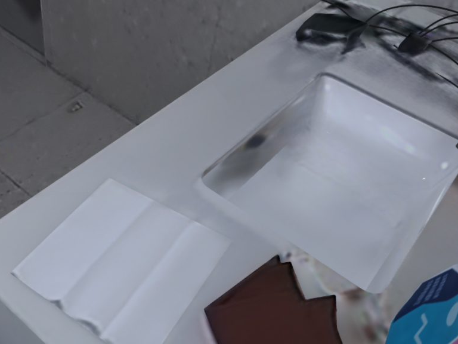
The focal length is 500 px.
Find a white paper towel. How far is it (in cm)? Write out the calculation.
Pixel: (92, 261)
Opposite edges: (65, 220), (188, 305)
Apparent size = √((188 - 65)² + (305 - 220)²) = 150 px
True size ≈ 21.3 cm
Depth = focal length × true size / apparent size = 500 × 21.3 / 150 = 71.0 cm
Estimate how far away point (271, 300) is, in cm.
65.6
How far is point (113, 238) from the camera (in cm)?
70.2
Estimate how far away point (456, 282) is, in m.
0.612
